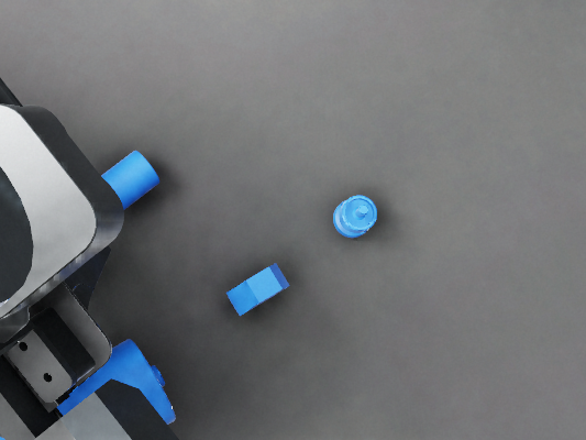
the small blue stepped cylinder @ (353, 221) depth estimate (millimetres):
538
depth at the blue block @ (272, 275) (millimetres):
517
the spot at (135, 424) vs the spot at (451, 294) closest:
spot at (135, 424)
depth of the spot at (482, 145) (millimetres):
565
